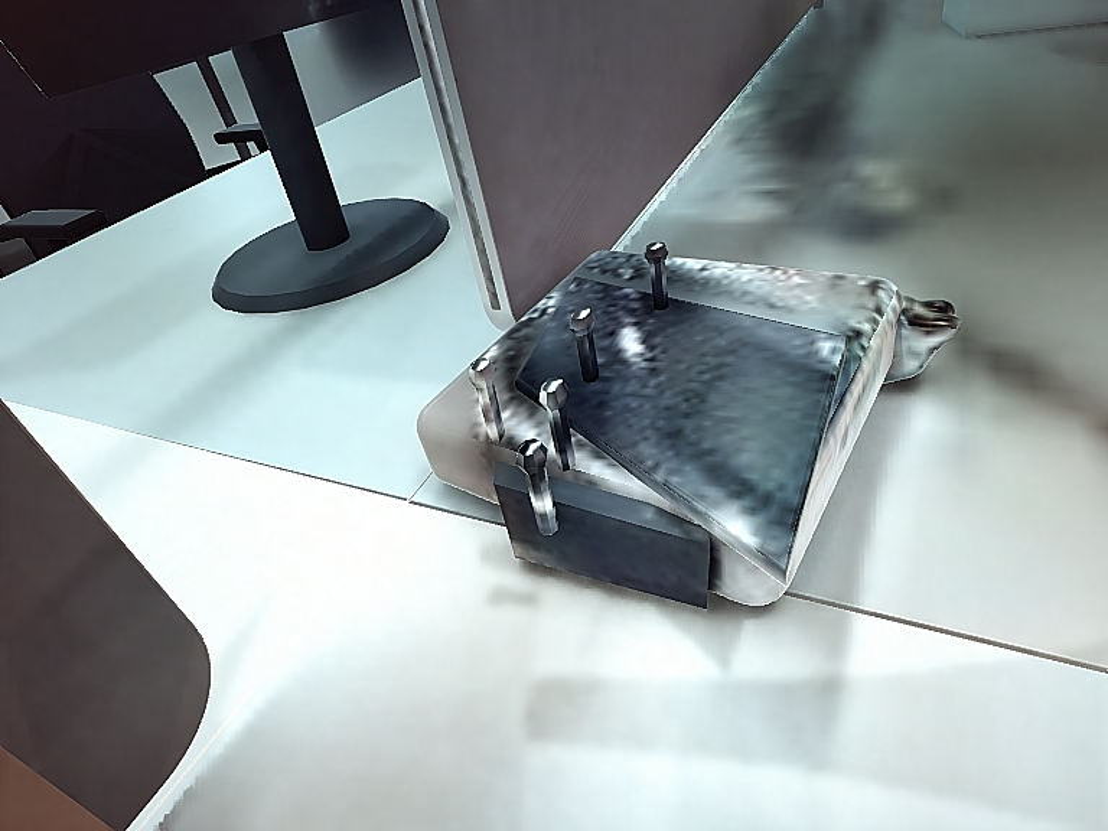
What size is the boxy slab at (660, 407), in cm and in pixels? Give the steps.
Actual span ≈ 14.4 cm
Edge pixels: (477, 358), (848, 458)
Span in pixels = √((848 - 477)² + (458 - 358)²) = 384 px
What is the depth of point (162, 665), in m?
0.19
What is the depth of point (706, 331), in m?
0.28
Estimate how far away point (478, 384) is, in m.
0.25
